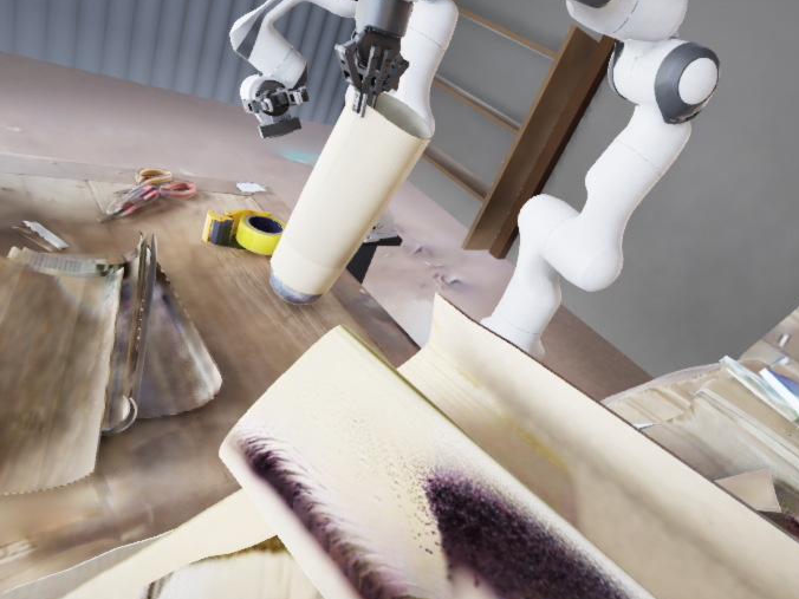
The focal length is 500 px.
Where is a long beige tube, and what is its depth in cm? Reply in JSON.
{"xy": [326, 201], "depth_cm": 86.1}
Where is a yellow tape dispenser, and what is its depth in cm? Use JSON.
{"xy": [245, 236], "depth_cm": 108.8}
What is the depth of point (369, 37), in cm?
70.6
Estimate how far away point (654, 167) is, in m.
0.88
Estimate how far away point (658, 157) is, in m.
0.87
